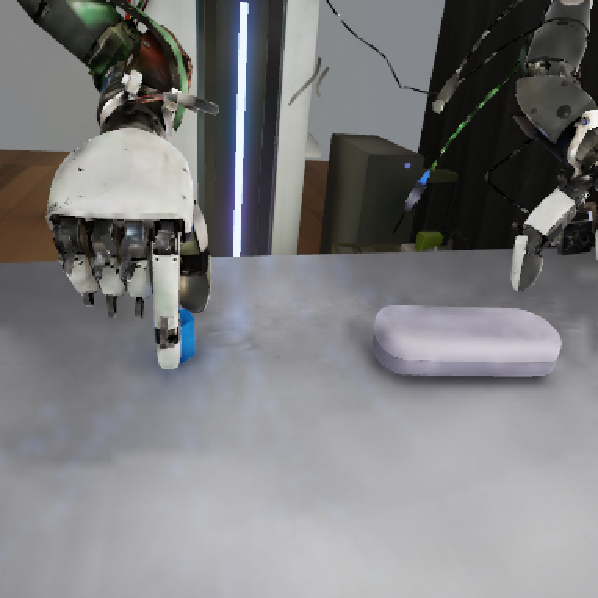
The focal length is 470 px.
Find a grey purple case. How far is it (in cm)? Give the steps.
Location: (457, 331)
Endpoints: (371, 340), (560, 340)
Span in the image = 560 - 371 = 189 px
Actual span ≈ 15.8 cm
Depth = focal length · actual span / span in the image = 470 · 15.8 / 189 = 39.3 cm
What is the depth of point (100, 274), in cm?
29.7
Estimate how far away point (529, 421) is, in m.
0.36
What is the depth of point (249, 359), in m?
0.40
